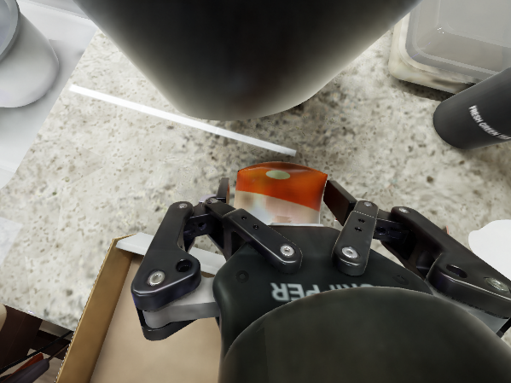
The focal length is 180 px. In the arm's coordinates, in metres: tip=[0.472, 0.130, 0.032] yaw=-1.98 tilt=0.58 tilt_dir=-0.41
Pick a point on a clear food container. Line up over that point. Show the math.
Clear food container: pixel (436, 79)
Where the gripper would land: (271, 184)
Gap right in the image: about 0.207 m
Gap up in the image: about 0.137 m
Image right, in the arm's axes = (cos(yaw), sin(yaw)) = (cos(-1.98), sin(-1.98)) = (-0.398, -0.917)
Image up, in the arm's axes = (-sin(yaw), cos(yaw)) = (0.917, -0.398)
Move = gap right * image right + gap up * image up = 0.207 * (-0.398, -0.917) + 0.137 * (0.917, -0.398) = (0.043, -0.244) m
Target = tip + move = (0.472, 0.130) + (0.043, -0.244) = (0.515, -0.114) m
Length of the move = sqrt(0.043^2 + (-0.244)^2) = 0.248 m
Lined up before moving (within 0.02 m)? 0.248 >= 0.02, so no
